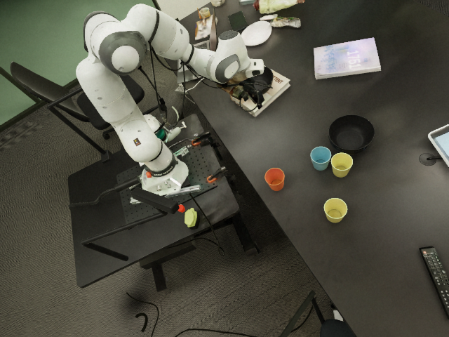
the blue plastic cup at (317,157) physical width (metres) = 0.07
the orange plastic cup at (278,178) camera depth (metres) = 1.21
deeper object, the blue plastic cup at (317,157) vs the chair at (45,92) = chair
